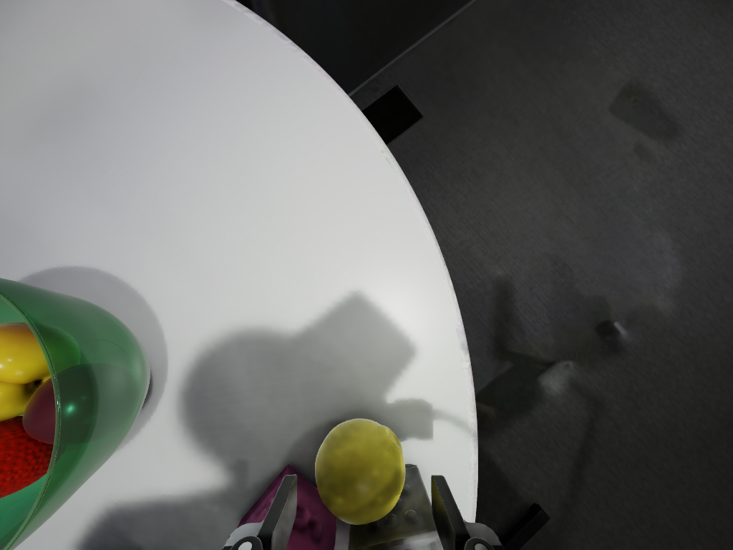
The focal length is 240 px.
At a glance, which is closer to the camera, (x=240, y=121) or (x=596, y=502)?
(x=240, y=121)

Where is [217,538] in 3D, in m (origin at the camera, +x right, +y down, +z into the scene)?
(-0.114, 0.202, 0.184)

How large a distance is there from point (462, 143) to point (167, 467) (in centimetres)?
161.1

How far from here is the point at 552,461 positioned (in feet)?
3.975

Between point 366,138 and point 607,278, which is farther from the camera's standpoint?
point 607,278

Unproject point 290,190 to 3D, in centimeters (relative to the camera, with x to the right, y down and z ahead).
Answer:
(-6.5, -7.3, 20.8)

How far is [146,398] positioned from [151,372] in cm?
2.0

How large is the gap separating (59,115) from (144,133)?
75 mm

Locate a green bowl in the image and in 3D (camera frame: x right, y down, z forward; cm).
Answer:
(90, 402), at (-14.1, 6.5, 12.3)

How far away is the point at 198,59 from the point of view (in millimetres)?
215

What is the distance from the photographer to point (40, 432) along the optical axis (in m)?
0.138

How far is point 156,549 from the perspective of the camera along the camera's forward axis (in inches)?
7.19

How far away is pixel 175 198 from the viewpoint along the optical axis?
0.204 meters

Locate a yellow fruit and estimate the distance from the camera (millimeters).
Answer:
[362, 476], 140 millimeters

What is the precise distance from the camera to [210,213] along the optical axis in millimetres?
204

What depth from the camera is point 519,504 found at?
3.907ft

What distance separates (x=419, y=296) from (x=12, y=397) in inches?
10.66

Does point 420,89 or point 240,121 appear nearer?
point 240,121

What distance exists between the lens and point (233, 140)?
21.0 cm
